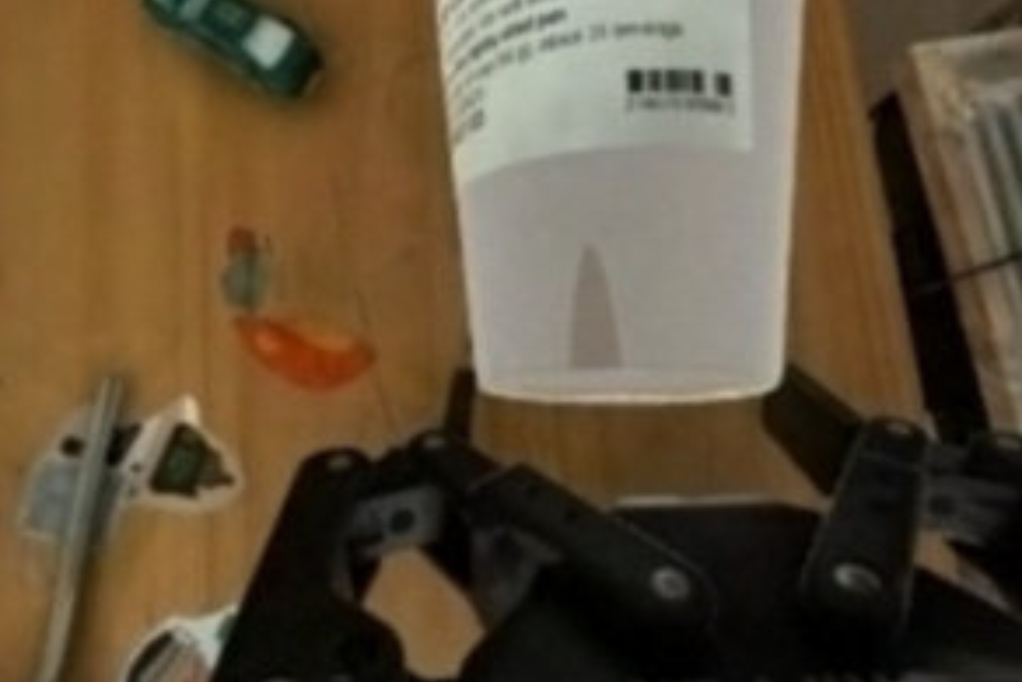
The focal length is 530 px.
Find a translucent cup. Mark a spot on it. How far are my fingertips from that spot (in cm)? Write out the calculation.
Where the fingertips would meet: pixel (617, 377), depth: about 17.2 cm
Translucent cup: pixel (561, 33), depth: about 11.4 cm
Forward = object depth - fingertip depth = 11.4 - 17.2 = -5.8 cm
Right of the fingertips: about -2.1 cm
Down from the fingertips: about -7.9 cm
Total distance = sqrt(forward^2 + right^2 + down^2) = sqrt((-5.8)^2 + (-2.1)^2 + (-7.9)^2) = 10.0 cm
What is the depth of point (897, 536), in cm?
7.8
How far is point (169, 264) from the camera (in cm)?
19.9
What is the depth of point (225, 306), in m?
0.198
